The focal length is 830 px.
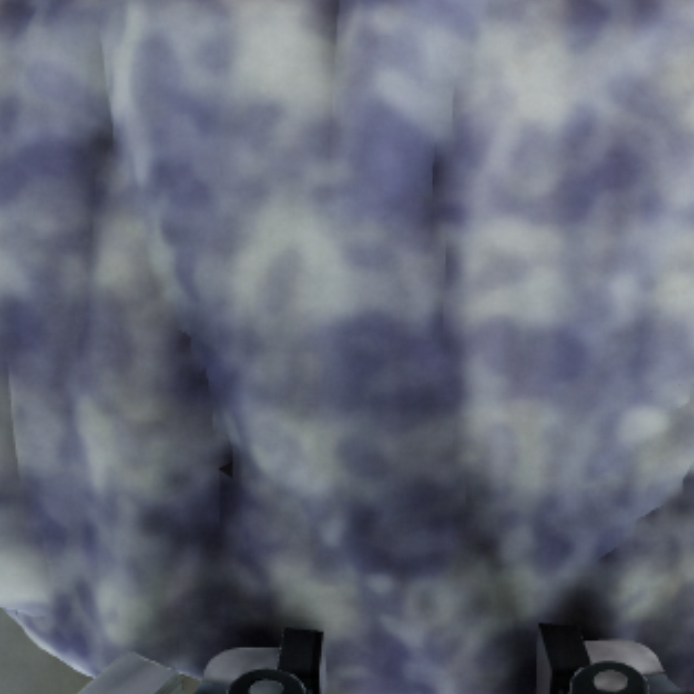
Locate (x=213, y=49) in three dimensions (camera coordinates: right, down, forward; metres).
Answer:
(-0.017, -0.037, 0.100)

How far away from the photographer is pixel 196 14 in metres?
0.10

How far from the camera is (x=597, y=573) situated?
5.21 inches

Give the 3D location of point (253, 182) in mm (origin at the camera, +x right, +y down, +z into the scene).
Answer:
(-12, -21, 106)

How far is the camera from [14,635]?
0.667 ft

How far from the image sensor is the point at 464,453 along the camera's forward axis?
0.424 feet

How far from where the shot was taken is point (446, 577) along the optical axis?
0.13 meters

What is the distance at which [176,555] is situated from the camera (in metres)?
0.13

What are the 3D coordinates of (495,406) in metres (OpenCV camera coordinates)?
(0.022, 0.009, 0.125)

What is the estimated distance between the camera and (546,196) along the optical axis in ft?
0.36

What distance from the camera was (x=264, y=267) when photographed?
0.11 m

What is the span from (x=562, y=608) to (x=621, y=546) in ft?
0.05

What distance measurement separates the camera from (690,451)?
0.406ft
